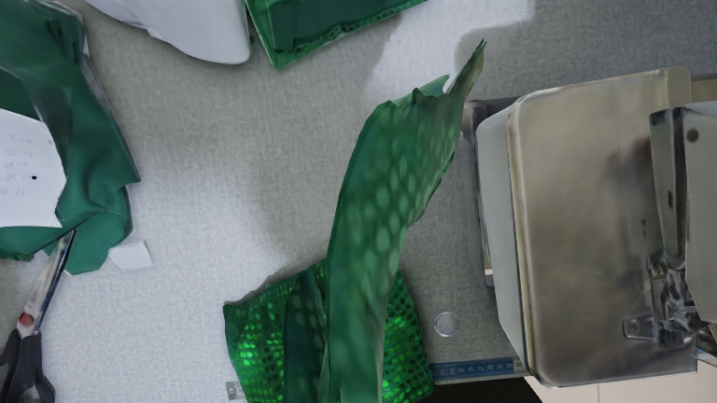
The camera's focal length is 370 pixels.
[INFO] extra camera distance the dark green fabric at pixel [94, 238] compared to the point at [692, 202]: 170 mm
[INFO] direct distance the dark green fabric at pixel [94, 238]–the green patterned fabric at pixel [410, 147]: 398 mm
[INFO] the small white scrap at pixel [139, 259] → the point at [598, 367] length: 419 mm
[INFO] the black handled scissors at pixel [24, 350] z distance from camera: 383 mm
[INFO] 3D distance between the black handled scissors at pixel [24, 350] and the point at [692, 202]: 580 mm
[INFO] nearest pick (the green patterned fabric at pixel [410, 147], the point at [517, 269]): the green patterned fabric at pixel [410, 147]
